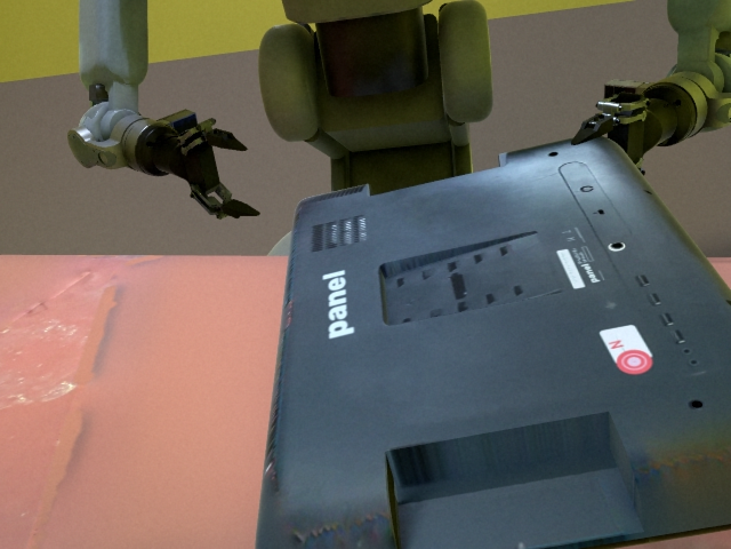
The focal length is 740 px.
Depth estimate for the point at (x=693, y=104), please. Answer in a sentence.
From where the picture was taken, the point at (x=693, y=104) is about 82.2cm away.
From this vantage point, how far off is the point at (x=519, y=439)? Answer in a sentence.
Relative to the camera, the point at (x=519, y=439) sits at a depth of 44.8cm.
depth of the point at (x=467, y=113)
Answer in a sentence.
The estimated depth of the point at (x=467, y=113) from the camera is 87.1cm.
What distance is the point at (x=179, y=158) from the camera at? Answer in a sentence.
From where the picture was taken, the point at (x=179, y=158) is about 95.7cm away.
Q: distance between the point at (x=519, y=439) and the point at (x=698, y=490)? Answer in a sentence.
The actual distance between the point at (x=519, y=439) and the point at (x=698, y=490) is close to 10.1cm.
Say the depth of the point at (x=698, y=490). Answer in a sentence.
Measured from the camera, the point at (x=698, y=490) is 39.7cm away.
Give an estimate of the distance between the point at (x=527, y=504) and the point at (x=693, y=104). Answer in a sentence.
The actual distance between the point at (x=527, y=504) and the point at (x=693, y=104) is close to 57.4cm.
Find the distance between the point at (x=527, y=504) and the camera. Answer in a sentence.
From where the picture was taken, the point at (x=527, y=504) is about 43.4cm away.
